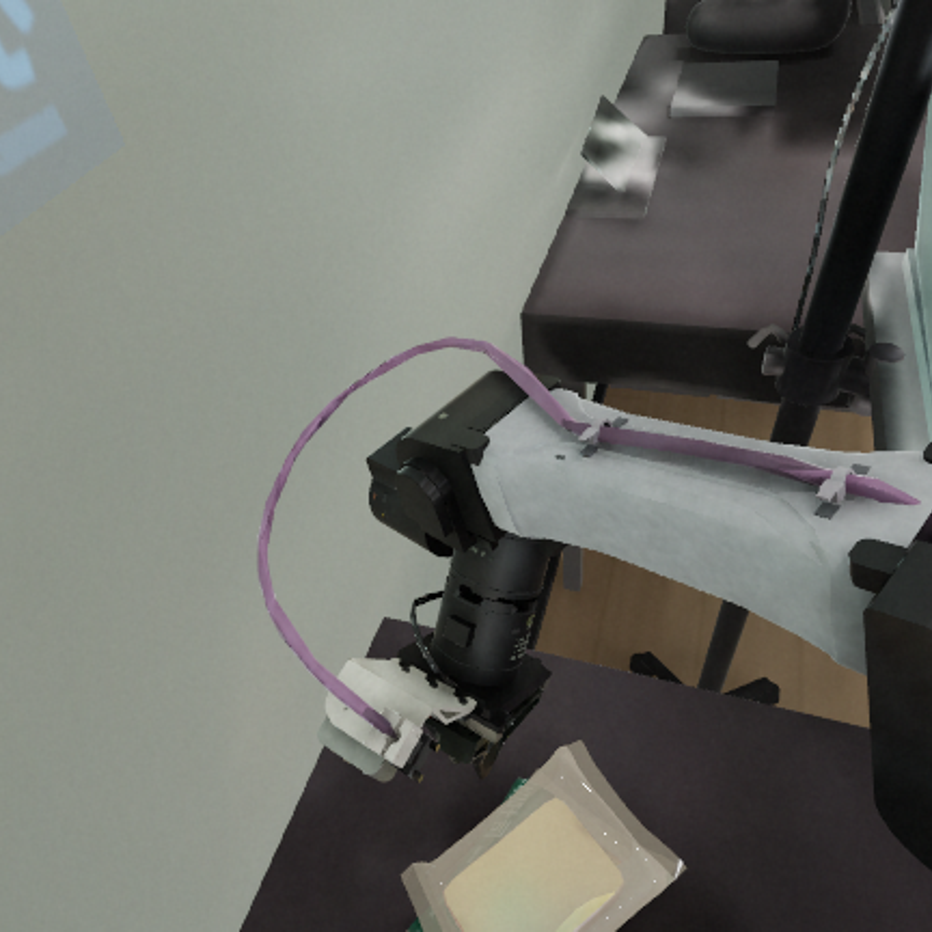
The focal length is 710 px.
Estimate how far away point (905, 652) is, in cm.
18.8
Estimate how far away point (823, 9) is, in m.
1.388
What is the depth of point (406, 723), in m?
0.336
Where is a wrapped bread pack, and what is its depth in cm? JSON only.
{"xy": [540, 874], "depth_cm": 45.6}
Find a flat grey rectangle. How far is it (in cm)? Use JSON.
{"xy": [702, 85], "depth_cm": 139.4}
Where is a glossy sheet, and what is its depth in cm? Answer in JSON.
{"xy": [607, 193], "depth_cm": 116.5}
